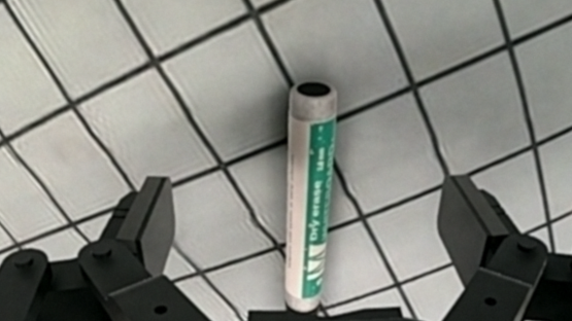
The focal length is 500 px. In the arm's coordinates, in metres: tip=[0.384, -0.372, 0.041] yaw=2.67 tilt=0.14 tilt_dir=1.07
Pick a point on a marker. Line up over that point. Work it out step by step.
Marker: at (305, 116)
Spot straight below the gripper: (306, 170)
Gap right in the image ≈ -0.001 m
Gap up in the image ≈ 0.022 m
Image right, in the arm's axes = (cos(yaw), sin(yaw)) = (cos(2.67), sin(2.67)) = (-0.891, 0.454)
Image up, in the arm's axes = (-sin(yaw), cos(yaw)) = (-0.454, -0.891)
Move = gap right * image right + gap up * image up = -0.001 * (-0.891, 0.454) + 0.022 * (-0.454, -0.891) = (-0.009, -0.020) m
Target = tip + move = (0.384, -0.372) + (-0.009, -0.020) = (0.375, -0.392) m
Length of the move = sqrt((-0.009)^2 + (-0.020)^2) = 0.022 m
Lined up to begin with (within 0.02 m)? 0.022 >= 0.02, so no
